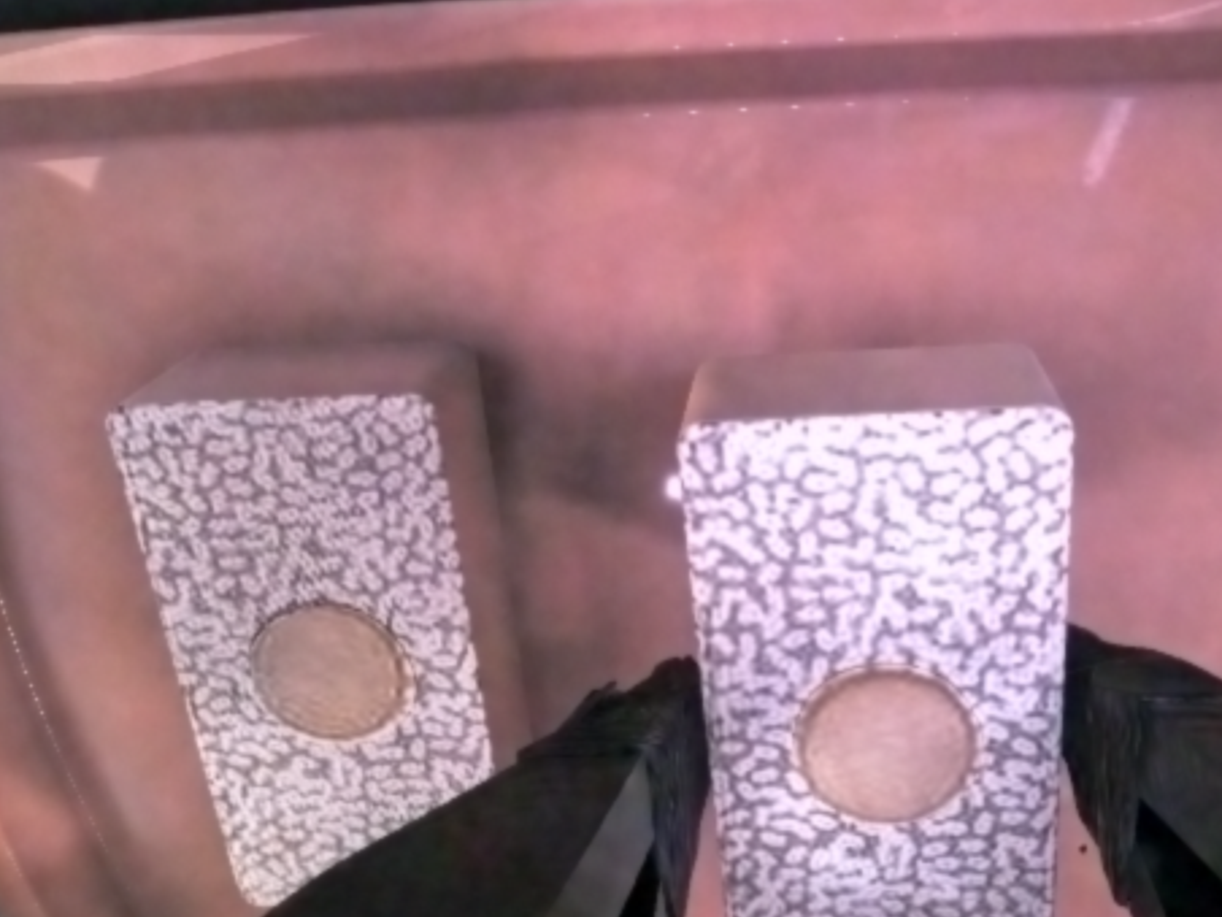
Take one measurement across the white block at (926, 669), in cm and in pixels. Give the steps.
True size ≈ 3.6 cm
Opposite edges: (700, 679), (1064, 663)
Size in the image = √((1064 - 700)² + (679 - 663)²) = 364 px
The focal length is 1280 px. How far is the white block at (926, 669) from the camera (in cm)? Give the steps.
Depth = focal length · true size / size in the image = 1280 · 3.6 / 364 = 12.7 cm
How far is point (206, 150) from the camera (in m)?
0.15
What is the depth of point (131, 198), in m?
0.15
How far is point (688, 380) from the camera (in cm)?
16.1
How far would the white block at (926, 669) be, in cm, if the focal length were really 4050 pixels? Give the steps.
Depth = focal length · true size / size in the image = 4050 · 3.6 / 364 = 40.1 cm
